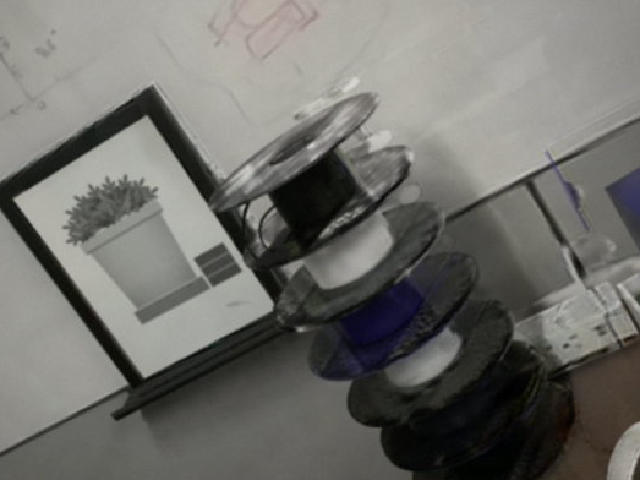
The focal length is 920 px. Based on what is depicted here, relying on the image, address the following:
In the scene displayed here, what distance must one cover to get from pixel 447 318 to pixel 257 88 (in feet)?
1.276

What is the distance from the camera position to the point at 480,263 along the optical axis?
1148 mm

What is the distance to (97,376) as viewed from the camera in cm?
128.6

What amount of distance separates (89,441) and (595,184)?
2.602ft

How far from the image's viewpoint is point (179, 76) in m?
1.095

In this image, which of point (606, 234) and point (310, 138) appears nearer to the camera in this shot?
point (310, 138)

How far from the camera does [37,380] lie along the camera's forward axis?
1.301m

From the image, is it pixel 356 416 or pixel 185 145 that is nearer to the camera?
pixel 356 416

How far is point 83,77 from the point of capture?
1.110 meters

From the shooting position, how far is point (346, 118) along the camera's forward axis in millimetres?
876

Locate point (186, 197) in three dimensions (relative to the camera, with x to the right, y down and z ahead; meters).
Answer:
(-0.165, -0.052, 1.135)

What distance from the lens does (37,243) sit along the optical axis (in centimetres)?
118.6

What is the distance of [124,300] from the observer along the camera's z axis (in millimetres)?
1200

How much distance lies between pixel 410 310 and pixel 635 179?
0.255 metres

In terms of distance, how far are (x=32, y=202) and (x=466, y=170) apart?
0.548 metres

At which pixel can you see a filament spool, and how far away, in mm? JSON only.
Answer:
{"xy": [322, 198], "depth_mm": 876}

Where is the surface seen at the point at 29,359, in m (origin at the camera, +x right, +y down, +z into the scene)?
(-0.408, 0.168, 1.288)

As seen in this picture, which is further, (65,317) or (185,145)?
(65,317)
